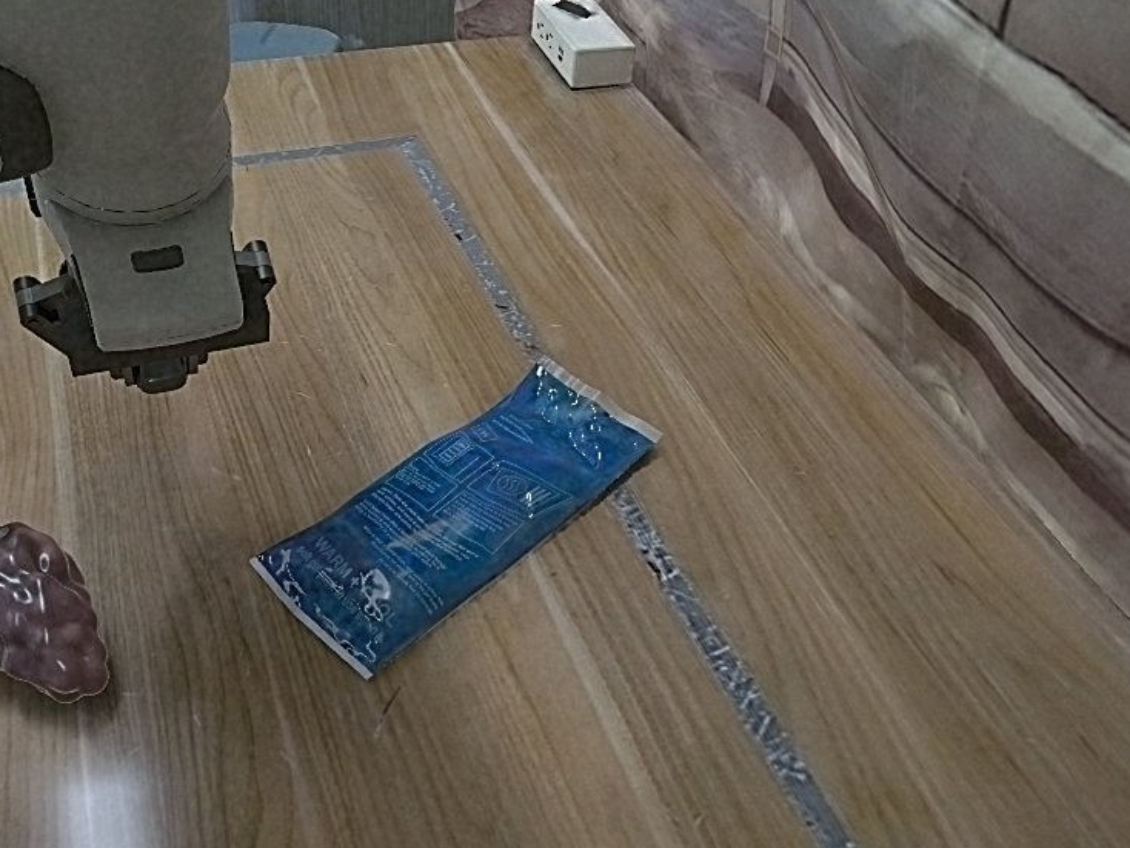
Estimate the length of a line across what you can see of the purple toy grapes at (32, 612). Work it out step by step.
Physical span: about 7.6 cm
Edge pixels: (4, 670), (63, 551)
Span in pixels = sqrt((63 - 4)^2 + (670 - 551)^2) = 133 px
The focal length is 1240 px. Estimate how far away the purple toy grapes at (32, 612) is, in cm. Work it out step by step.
Depth = focal length * physical span / span in pixels = 1240 * 7.6 / 133 = 70.9 cm
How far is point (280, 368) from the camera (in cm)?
94.5
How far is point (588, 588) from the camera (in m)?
0.788
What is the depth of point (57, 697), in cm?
68.5
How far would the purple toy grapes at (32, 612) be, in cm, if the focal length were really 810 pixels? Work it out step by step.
Depth = focal length * physical span / span in pixels = 810 * 7.6 / 133 = 46.3 cm
